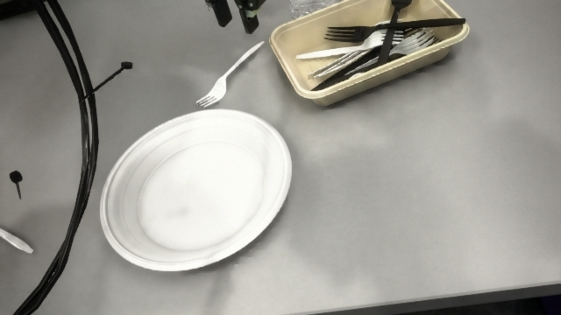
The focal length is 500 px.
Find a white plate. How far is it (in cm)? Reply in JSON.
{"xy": [196, 191], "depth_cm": 58.9}
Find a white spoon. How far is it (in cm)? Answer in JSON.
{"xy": [21, 245], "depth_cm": 59.1}
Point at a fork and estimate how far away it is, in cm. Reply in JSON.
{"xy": [219, 89], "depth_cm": 69.1}
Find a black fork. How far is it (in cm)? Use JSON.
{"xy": [386, 45], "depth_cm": 63.2}
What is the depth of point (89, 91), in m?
0.37
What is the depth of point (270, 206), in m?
0.53
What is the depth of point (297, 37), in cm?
68.3
